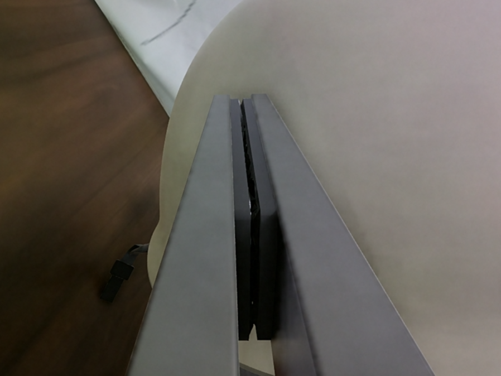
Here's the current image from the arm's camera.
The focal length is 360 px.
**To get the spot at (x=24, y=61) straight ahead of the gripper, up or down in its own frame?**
It's down in the gripper's frame.

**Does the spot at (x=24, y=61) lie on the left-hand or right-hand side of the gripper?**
Looks like left.

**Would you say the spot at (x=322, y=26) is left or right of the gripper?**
Going by the photo, right.

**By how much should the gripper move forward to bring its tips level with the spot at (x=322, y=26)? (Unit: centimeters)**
2cm from the fingertips.

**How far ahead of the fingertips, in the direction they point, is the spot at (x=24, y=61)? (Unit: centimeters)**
Around 33cm to go.

